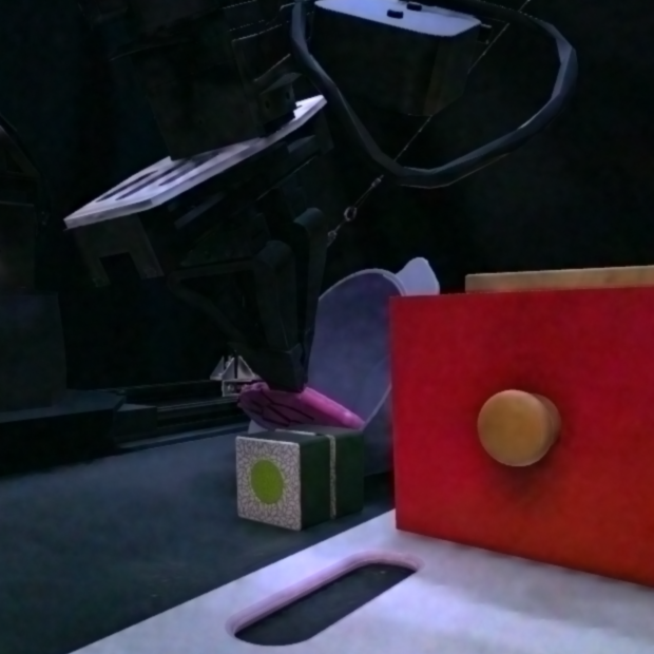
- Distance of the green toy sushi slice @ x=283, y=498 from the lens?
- 295 mm
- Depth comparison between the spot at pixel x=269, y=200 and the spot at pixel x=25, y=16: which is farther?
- The spot at pixel x=25, y=16
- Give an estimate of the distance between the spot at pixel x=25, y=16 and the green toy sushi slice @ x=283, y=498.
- 603 mm
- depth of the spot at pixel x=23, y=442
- 399 mm
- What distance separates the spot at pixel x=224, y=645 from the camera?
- 175 mm
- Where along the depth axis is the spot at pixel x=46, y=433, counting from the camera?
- 412 mm
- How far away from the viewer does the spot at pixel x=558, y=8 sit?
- 683 mm
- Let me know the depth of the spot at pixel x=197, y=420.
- 587 mm
